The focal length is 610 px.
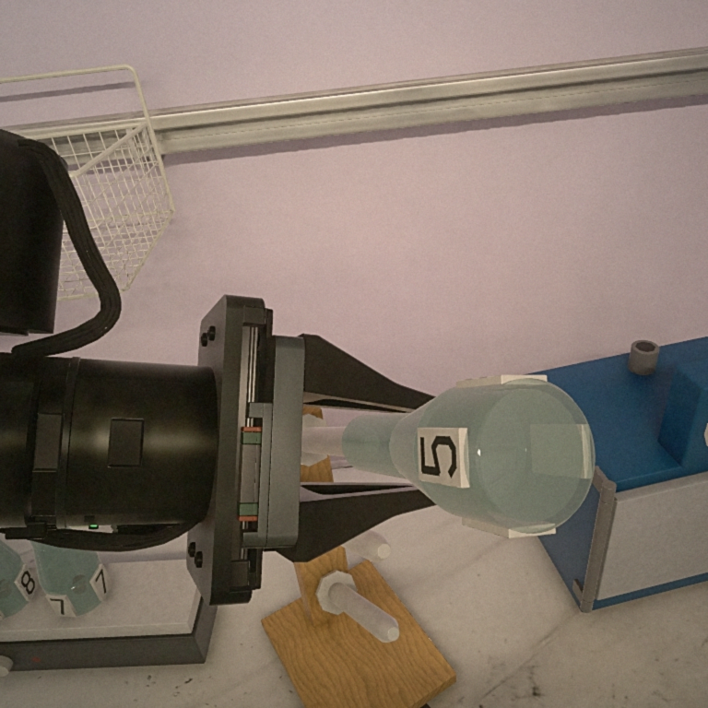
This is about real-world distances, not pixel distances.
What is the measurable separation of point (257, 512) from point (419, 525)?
43.8 cm

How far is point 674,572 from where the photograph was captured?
0.485 m

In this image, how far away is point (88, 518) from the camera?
0.194 m

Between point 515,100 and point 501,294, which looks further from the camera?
point 501,294

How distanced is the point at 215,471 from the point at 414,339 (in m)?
0.452

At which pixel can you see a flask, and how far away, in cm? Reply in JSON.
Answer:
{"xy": [524, 476], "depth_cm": 17.5}

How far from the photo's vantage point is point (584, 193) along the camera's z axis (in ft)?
1.796

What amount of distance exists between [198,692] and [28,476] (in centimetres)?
38.3

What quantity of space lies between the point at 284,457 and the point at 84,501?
0.063 m

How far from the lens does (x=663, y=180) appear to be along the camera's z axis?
0.543 metres

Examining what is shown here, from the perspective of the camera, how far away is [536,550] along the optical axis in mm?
568

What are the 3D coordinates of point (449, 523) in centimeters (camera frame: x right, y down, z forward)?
(9.5, 16.9, 60.5)

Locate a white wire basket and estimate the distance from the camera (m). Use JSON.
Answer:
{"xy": [121, 142], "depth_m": 0.413}

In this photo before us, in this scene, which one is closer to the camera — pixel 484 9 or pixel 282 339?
pixel 282 339

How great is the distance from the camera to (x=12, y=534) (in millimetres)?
194

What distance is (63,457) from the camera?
0.595 ft

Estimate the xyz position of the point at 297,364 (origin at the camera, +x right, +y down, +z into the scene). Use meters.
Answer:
(-0.019, 0.004, 0.206)

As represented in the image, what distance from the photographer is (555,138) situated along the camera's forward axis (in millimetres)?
519

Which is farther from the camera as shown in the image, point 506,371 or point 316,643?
point 506,371
